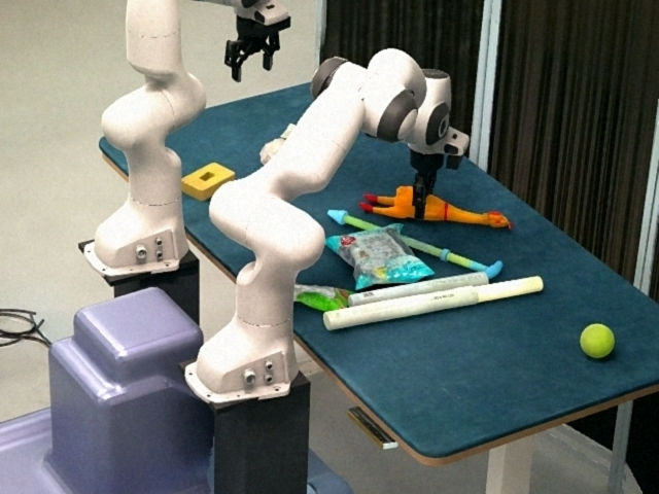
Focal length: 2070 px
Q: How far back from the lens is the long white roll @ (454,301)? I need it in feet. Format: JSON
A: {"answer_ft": 14.0}
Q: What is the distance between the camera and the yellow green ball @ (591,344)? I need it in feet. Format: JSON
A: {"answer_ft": 13.5}
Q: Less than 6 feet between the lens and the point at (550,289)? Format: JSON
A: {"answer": false}
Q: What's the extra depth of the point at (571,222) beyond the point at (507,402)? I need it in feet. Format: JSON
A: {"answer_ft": 2.4}
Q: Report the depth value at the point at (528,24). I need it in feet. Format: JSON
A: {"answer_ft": 15.1}
